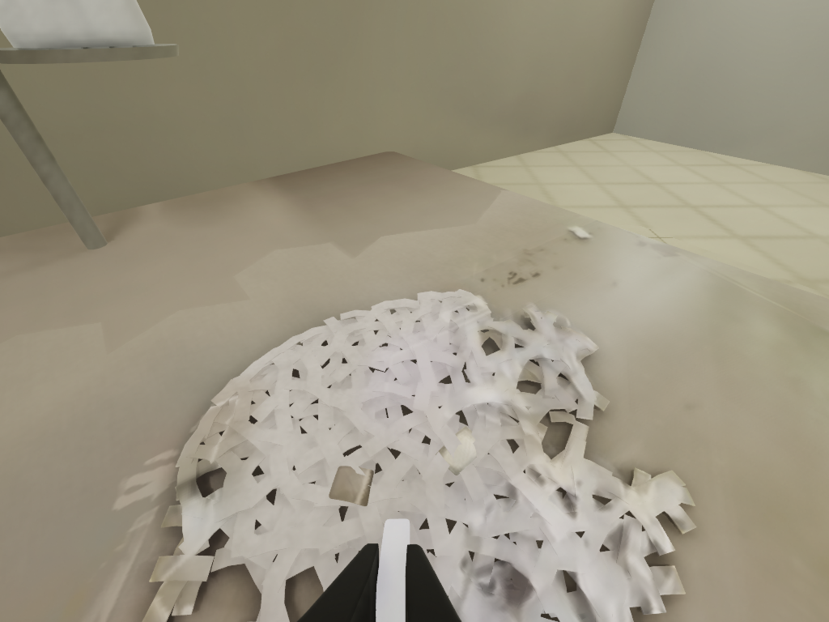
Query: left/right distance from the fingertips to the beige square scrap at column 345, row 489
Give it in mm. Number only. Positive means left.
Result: 18
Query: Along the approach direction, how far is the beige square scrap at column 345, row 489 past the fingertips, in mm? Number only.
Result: 33
